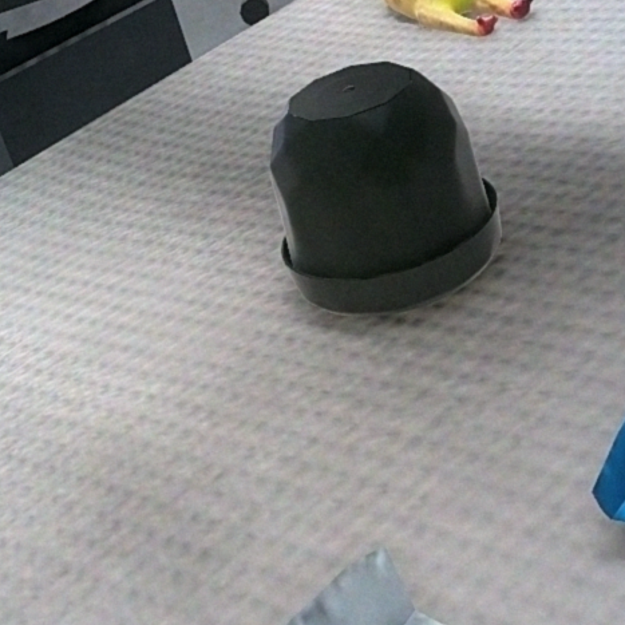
Operator: Depth to pixel [66, 28], please. Reply in plain English.
Robot: I'd estimate 979 mm.
Operator: Work out how far the black dice container at [410, 293] is from the camera's viewpoint. Reply in plain English.
Robot: Maybe 572 mm.
Operator: What's the straight distance from pixel [7, 166] over to the black dice container at [410, 293]? Reply in plain English.
Robot: The distance is about 464 mm.
Operator: How far away does pixel [301, 196] sit from the point where this was shot? Reply in plain English.
Robot: Close to 568 mm.
Operator: Depth reading at pixel [462, 244]? Reply in plain English.
Robot: Depth: 571 mm.
Operator: what depth is pixel [352, 566] at
Reply in plain English.
Robot: Estimated at 420 mm.
